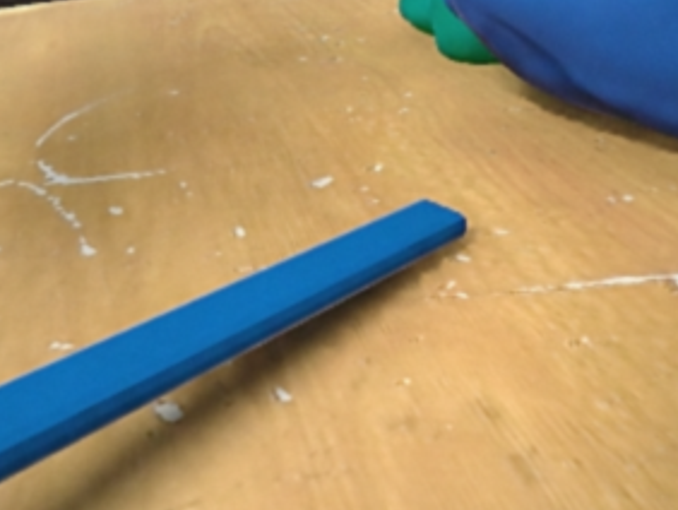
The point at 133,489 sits 13.2 cm from the camera.
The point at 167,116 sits 28.9 cm from the camera.
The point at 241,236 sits 20.6 cm from the camera.
